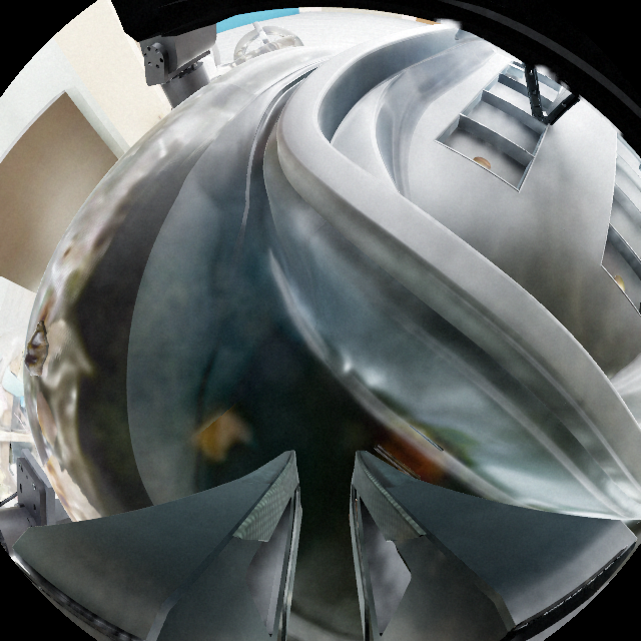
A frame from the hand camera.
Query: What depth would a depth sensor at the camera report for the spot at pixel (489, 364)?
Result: 54 millimetres
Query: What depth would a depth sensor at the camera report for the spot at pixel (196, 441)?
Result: 100 millimetres
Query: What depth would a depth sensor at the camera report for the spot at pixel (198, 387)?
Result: 102 millimetres
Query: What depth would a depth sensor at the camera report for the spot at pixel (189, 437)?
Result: 98 millimetres
